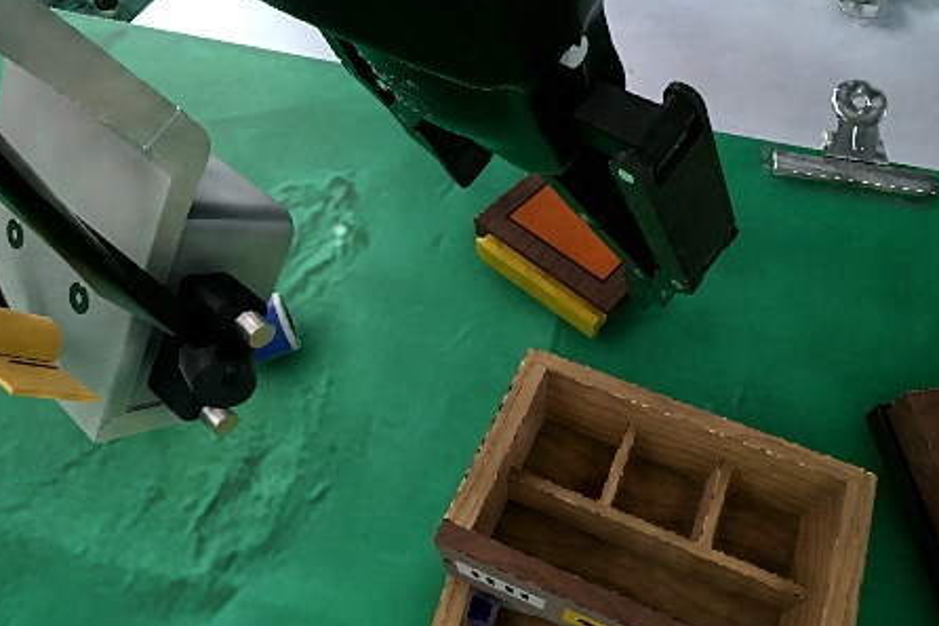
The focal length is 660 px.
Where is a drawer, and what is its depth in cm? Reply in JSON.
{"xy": [535, 523], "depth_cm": 18.0}
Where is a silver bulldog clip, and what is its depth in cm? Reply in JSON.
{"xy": [853, 127], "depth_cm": 31.3}
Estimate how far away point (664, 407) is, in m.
0.166
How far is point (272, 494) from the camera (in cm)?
22.2
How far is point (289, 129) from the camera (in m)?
0.317
